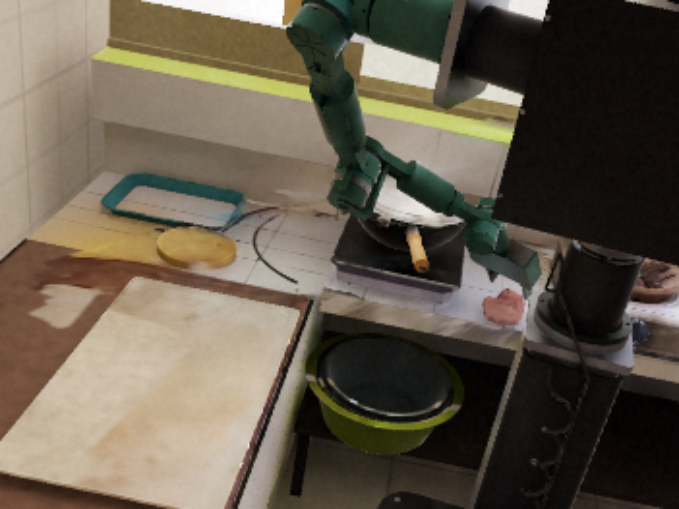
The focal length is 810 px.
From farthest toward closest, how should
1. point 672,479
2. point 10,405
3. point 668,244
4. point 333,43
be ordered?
point 672,479 → point 10,405 → point 333,43 → point 668,244

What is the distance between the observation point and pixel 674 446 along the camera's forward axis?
205.3 centimetres

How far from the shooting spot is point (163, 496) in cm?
114.1

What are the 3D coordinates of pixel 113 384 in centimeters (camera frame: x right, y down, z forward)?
(-37.5, 21.5, 134.6)

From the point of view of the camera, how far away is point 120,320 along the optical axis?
4.964 ft

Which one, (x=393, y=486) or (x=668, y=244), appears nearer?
(x=668, y=244)

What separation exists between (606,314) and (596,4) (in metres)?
0.402

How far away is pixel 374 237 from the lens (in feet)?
5.919

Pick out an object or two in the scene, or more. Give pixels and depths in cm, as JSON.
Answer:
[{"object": "round yellow chopping board", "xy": [198, 254], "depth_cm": 181.9}, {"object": "teal basket", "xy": [147, 180], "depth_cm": 214.2}, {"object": "green basin", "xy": [409, 440], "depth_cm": 183.2}, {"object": "beige cutting board", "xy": [173, 434], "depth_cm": 125.7}, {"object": "black wok", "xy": [424, 237], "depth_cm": 173.4}]

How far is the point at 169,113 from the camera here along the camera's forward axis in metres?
2.015

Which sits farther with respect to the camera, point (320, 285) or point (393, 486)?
point (393, 486)

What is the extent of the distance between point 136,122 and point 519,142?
131.1cm

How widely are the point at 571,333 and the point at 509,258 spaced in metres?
0.542

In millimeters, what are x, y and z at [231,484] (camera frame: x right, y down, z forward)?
(-159, 339, 1178)

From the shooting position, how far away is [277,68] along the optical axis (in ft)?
6.652

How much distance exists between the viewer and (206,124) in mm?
2014

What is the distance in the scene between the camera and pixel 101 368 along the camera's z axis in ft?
4.522

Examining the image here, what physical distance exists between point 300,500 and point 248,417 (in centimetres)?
90.8
